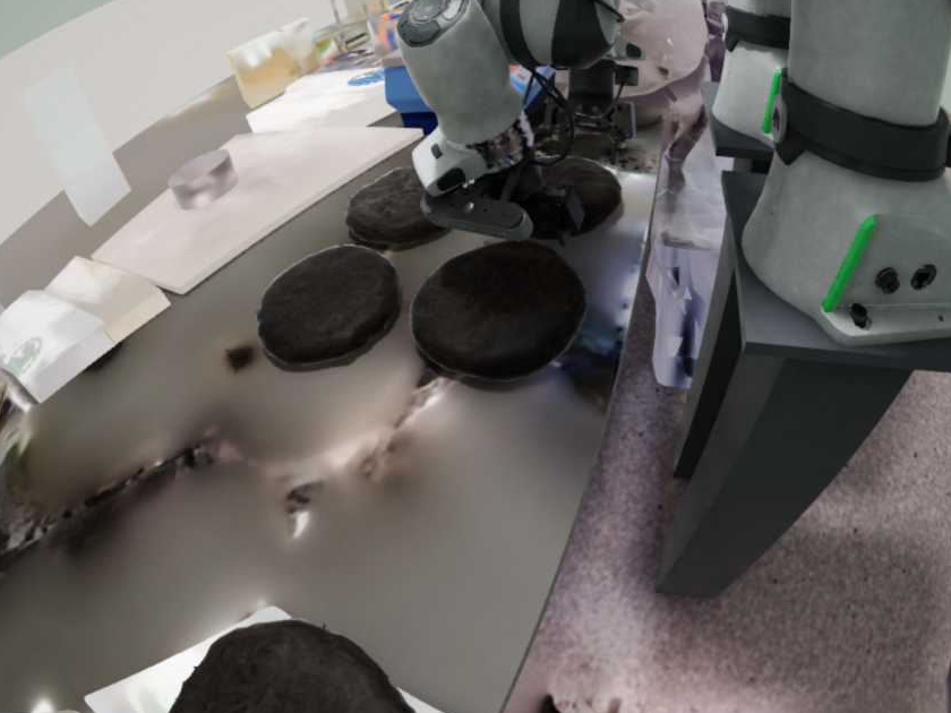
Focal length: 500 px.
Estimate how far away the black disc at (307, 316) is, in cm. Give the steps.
True size ≈ 19.8 cm
Opposite edges: (261, 344), (393, 267)
Size in the image = √((393 - 261)² + (344 - 267)²) = 153 px
Distance = focal length · true size / size in the image = 500 · 19.8 / 153 = 64.7 cm
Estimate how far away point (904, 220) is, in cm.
21.2
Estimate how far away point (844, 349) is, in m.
0.253
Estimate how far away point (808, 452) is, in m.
0.397
